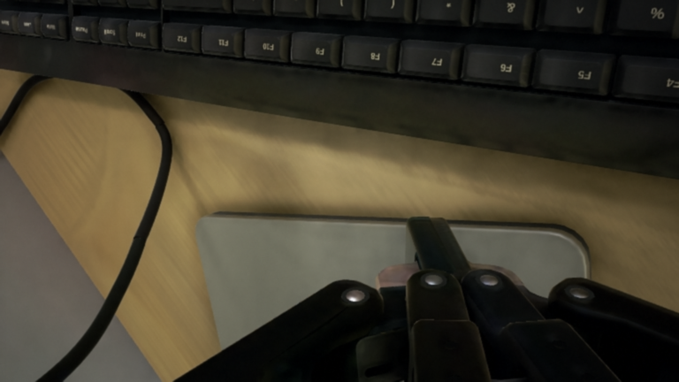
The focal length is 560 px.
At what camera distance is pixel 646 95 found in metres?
0.15

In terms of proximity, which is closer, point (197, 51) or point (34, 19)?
point (197, 51)

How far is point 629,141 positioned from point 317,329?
0.11 metres

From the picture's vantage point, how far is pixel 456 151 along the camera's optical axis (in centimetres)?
21.3

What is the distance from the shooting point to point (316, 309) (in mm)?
115

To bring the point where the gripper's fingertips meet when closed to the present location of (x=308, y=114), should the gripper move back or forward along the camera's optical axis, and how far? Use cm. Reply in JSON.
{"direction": "forward", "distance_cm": 3.6}

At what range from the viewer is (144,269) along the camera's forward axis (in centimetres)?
33.8

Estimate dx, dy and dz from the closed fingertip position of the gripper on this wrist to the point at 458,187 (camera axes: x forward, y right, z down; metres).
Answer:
(0.044, 0.020, -0.018)

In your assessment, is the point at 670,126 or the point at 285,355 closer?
the point at 285,355

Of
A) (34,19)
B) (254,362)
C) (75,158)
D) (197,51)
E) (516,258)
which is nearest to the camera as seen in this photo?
(254,362)

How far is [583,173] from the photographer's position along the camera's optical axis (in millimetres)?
191

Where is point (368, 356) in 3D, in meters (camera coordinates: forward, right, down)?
(0.119, 0.006, 0.035)

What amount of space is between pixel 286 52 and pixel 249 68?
0.065 ft

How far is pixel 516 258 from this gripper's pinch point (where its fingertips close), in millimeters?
49

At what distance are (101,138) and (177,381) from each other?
0.26 meters

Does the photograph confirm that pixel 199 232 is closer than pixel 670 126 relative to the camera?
No

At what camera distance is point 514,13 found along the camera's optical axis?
0.16 metres

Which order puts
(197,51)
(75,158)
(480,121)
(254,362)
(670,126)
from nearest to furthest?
(254,362) < (670,126) < (480,121) < (197,51) < (75,158)

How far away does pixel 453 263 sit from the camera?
139 millimetres

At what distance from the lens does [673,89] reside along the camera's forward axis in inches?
5.74

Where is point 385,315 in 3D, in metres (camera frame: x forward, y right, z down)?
(0.122, 0.010, 0.027)

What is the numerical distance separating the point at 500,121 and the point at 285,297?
0.14 meters

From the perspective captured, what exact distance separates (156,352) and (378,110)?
0.809 feet

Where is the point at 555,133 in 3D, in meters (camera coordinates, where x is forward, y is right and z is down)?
(0.167, 0.064, -0.017)

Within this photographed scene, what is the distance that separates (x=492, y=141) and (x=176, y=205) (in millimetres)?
190

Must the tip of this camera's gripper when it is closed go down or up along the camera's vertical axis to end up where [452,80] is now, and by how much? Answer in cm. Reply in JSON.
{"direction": "up", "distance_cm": 5.3}

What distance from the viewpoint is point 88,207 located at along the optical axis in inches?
13.74
